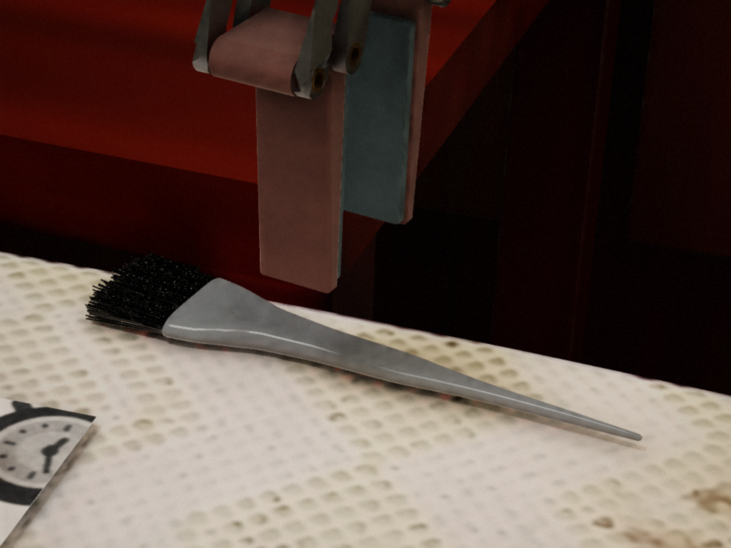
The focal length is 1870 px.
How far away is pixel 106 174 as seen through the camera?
2.194 feet

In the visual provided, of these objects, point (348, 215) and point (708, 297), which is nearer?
point (348, 215)

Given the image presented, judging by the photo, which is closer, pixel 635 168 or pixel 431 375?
pixel 431 375

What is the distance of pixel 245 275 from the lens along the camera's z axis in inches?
26.33

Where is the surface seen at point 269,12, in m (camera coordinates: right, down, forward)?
(-0.023, -0.064, 0.454)

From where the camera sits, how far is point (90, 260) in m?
1.385

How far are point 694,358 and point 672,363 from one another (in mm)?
16

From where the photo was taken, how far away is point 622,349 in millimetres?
1293

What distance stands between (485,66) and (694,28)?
1.256 ft

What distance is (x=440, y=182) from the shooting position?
1263 mm

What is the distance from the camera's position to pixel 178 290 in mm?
546

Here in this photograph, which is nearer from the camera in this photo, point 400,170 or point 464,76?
point 400,170

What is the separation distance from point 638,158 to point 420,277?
187mm

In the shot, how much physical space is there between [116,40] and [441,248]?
56.5cm

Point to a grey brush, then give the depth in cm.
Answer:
(166, 310), 53.5 cm

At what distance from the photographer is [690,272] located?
4.105ft

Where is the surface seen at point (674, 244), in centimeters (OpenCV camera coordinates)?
(20.4, -2.0, 123.6)

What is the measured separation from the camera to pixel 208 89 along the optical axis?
2.357 feet
